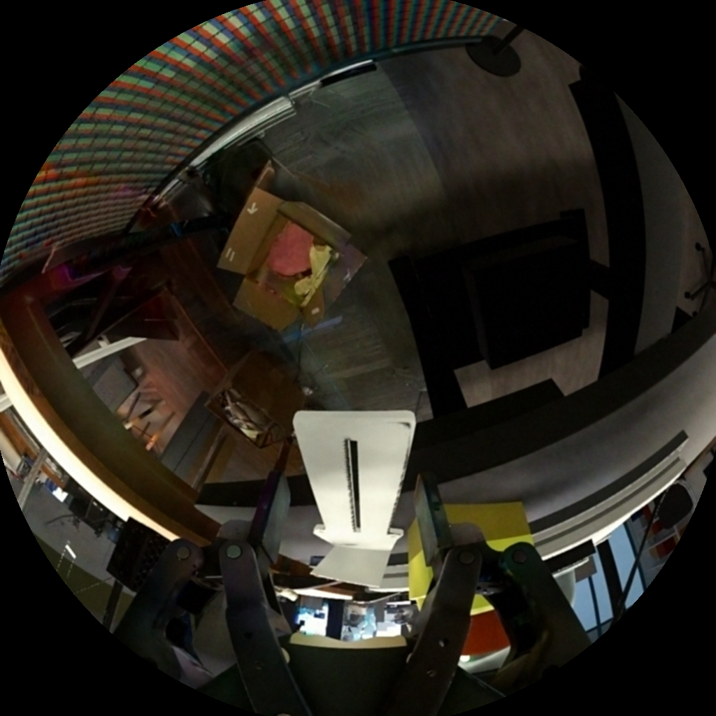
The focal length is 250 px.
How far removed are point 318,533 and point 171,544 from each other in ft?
0.399

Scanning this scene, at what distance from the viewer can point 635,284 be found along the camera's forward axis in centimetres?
7.3

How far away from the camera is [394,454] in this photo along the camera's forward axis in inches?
3.47

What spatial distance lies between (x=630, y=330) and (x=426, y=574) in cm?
17.7

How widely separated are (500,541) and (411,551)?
0.057 m

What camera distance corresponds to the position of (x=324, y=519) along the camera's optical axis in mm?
132

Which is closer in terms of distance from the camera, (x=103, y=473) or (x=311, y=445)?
(x=311, y=445)

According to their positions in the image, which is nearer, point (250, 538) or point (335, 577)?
point (250, 538)

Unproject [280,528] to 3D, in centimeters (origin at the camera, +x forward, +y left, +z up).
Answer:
(8.7, 3.2, -7.1)

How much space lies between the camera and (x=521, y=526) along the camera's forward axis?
110 mm

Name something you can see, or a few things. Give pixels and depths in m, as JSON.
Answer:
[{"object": "white bracket", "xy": [330, 442], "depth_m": 0.087}]

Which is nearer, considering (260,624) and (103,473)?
(260,624)

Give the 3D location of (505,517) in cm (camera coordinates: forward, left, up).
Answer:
(11.7, -9.1, -9.8)

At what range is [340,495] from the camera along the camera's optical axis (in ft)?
0.363

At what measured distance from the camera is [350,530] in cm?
14.2

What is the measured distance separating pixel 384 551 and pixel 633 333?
23.9 centimetres

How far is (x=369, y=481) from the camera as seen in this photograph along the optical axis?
0.101 meters

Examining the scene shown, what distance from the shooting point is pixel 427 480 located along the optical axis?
0.094m
